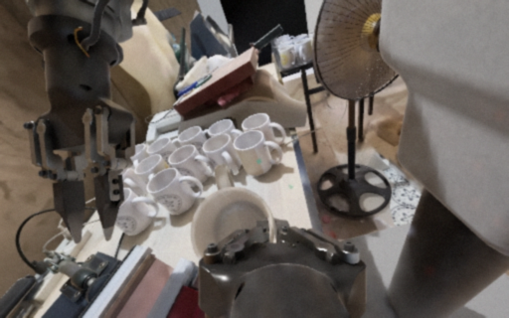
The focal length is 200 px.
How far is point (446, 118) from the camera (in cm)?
21.0
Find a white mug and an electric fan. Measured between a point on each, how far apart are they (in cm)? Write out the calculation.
White mug: pixel (255, 154), depth ≈ 49.9 cm
Electric fan: pixel (339, 27), depth ≈ 53.0 cm
Difference in the image plane ≈ 40.9 cm
Depth difference = 53.0 − 49.9 = 3.1 cm
Straight-line distance = √(difference in the image plane² + depth difference²) = √(40.9² + 3.1²) = 41.0 cm
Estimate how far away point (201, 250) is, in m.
0.199
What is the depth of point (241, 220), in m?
0.284
